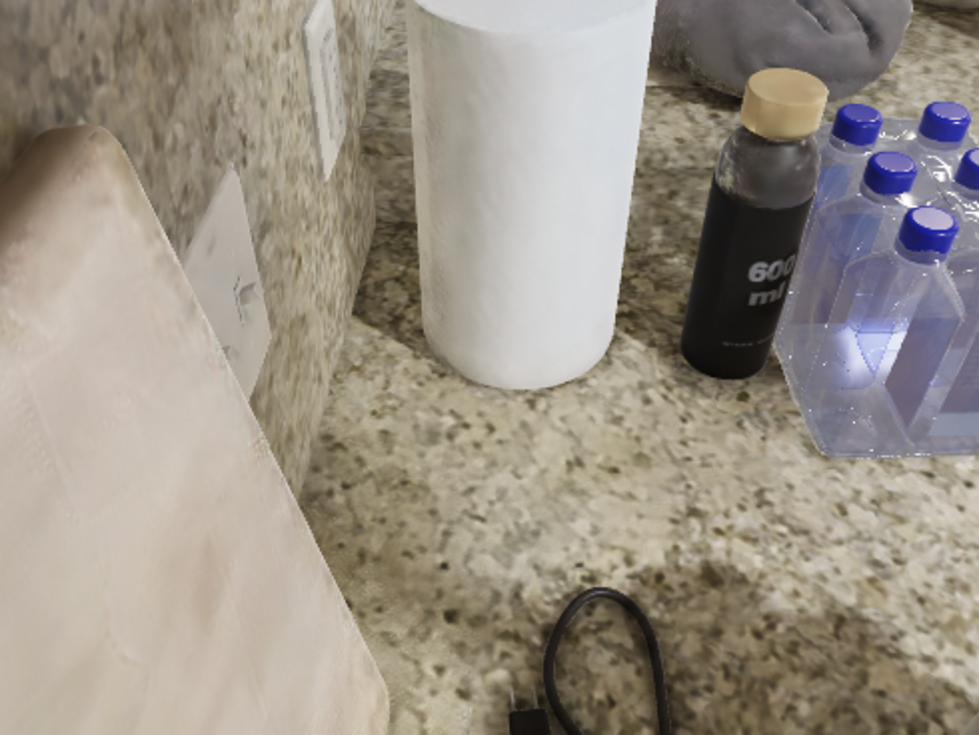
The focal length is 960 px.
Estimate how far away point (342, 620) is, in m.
0.47
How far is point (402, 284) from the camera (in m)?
0.82
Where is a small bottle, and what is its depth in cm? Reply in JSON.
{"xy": [774, 146], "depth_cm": 60.2}
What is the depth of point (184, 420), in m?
0.33
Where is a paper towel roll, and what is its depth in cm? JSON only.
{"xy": [554, 200], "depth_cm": 60.6}
